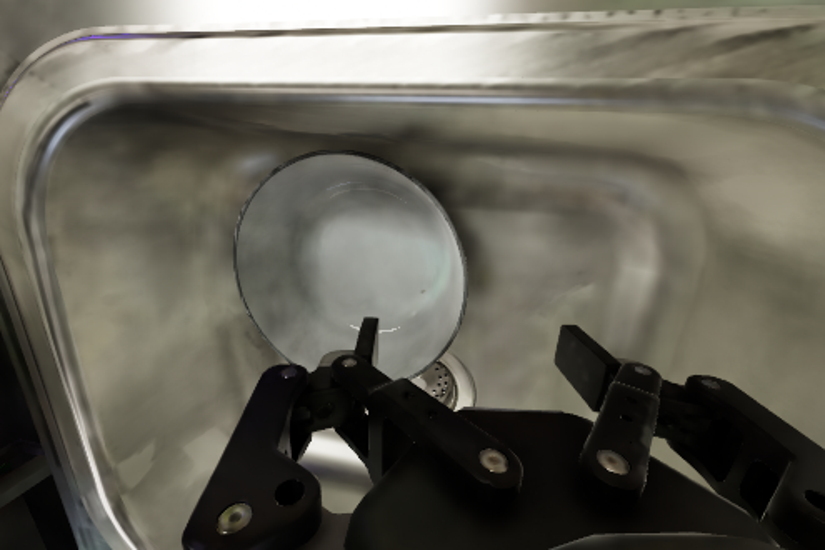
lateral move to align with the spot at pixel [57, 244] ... left by 0.235 m
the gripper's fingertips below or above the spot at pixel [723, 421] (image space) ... above
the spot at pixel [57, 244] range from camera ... 0.198 m
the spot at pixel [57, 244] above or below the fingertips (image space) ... above
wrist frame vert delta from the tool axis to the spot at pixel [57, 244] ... up by 0.036 m
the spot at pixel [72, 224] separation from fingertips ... 0.240 m
